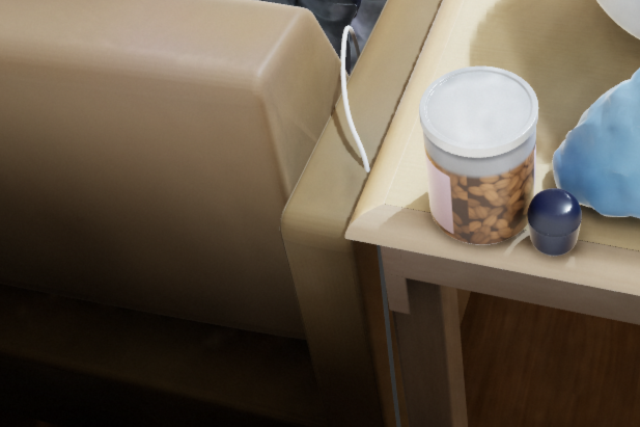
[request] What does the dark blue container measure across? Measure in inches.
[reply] 1.5 in
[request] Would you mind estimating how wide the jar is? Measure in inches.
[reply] 3.3 in
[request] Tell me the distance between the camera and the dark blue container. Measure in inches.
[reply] 30.9 in
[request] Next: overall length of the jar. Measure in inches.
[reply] 5.5 in
